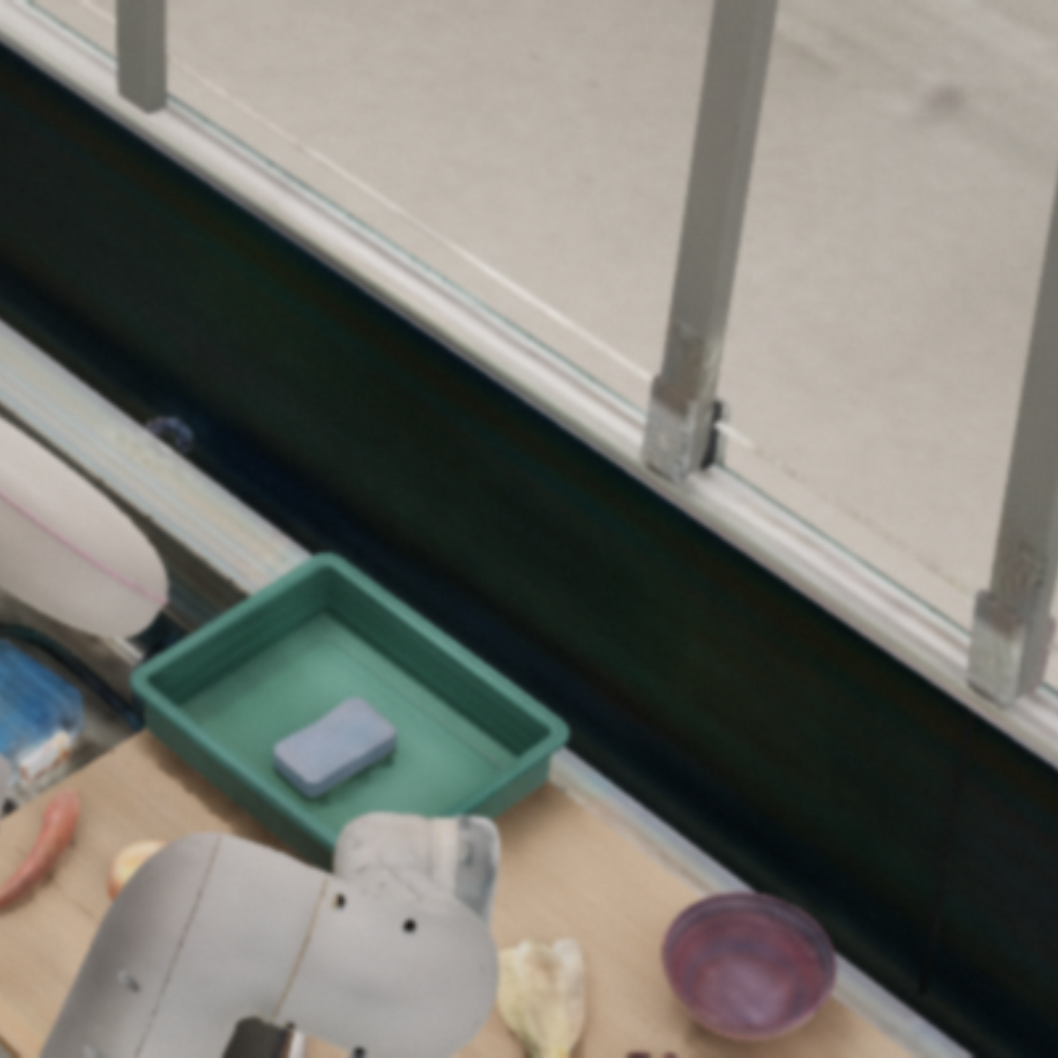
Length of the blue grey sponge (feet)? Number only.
0.4
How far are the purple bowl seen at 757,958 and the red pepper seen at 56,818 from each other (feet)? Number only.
2.1
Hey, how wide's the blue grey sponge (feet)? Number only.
0.2
